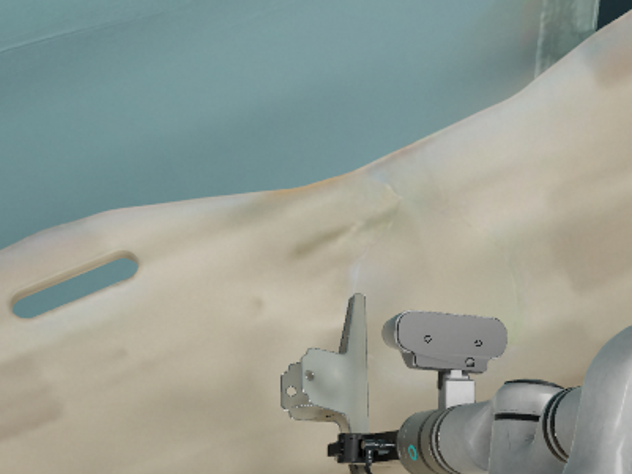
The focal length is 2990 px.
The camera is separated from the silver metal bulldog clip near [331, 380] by 2.57 m.
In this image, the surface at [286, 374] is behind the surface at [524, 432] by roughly 0.35 m.
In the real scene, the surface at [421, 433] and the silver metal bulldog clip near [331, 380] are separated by 0.20 m, point to point.
